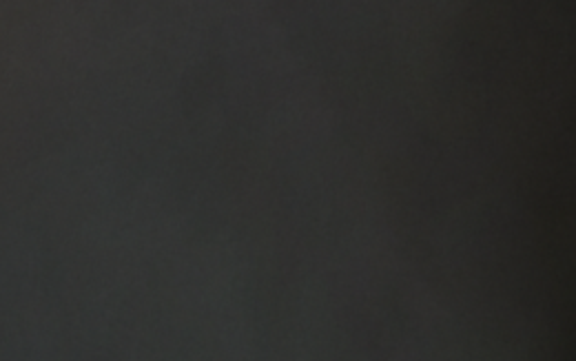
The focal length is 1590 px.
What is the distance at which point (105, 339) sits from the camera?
9.98 inches

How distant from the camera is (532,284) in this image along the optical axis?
8.02 inches

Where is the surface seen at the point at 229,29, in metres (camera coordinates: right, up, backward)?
(-0.010, 0.027, -0.283)

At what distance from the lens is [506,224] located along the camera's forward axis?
0.213 meters

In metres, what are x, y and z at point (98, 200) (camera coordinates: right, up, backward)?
(-0.033, -0.003, -0.278)

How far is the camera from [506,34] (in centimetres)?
23.6

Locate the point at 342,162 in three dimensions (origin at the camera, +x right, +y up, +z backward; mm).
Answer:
(8, 3, -242)

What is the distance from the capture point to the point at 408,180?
9.07 inches

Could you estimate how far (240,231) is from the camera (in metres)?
0.248

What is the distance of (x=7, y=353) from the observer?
0.879ft

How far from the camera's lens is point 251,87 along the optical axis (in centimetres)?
26.9

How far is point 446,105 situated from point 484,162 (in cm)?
1.6

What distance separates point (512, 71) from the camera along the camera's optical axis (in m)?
0.230
